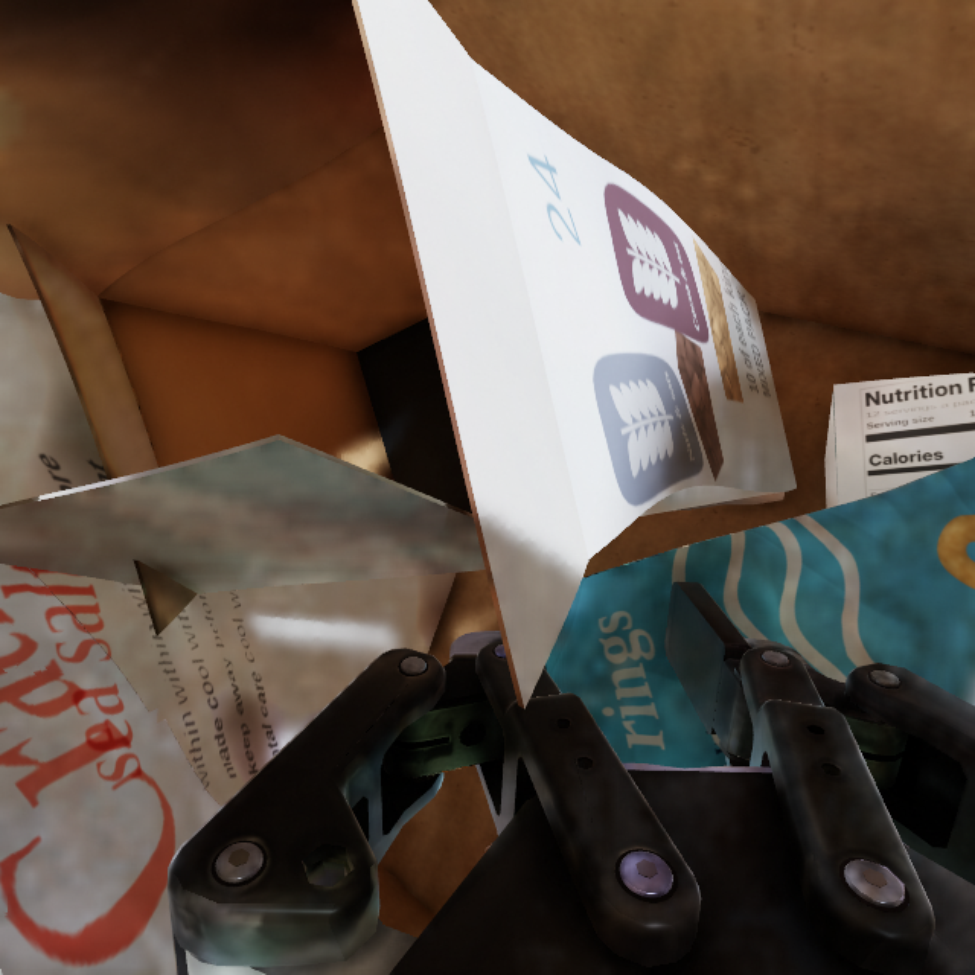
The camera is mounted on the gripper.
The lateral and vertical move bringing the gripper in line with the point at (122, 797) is 0.145 m to the left and 0.068 m down.
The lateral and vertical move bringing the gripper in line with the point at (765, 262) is 0.104 m to the right and 0.103 m up.
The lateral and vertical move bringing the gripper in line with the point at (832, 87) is 0.077 m to the right and 0.147 m up.
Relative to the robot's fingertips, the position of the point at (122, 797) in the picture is lower.
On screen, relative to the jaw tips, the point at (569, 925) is lower.
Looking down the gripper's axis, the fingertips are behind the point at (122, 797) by 0.007 m.
